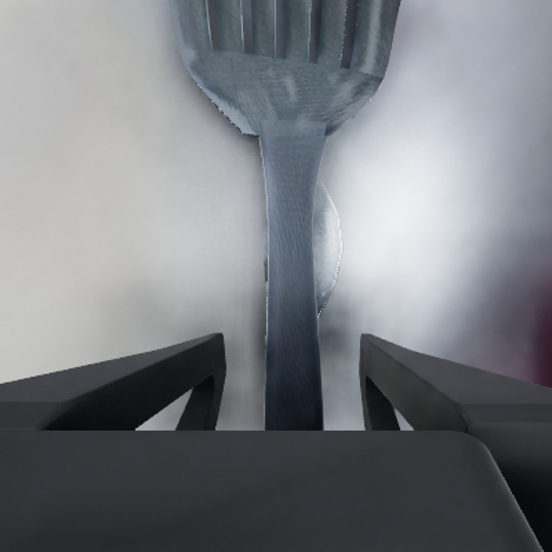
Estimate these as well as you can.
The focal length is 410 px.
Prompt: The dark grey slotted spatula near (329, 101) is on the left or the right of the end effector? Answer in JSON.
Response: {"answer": "right"}

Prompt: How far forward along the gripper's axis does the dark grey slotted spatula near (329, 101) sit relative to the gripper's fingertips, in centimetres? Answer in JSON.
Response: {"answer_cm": 3.9}

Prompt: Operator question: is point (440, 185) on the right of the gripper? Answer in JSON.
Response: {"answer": true}

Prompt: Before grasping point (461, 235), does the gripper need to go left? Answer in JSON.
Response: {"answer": false}

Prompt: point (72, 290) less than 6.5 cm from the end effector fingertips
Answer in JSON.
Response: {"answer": false}

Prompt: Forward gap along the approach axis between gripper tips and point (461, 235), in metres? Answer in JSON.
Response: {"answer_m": 0.033}

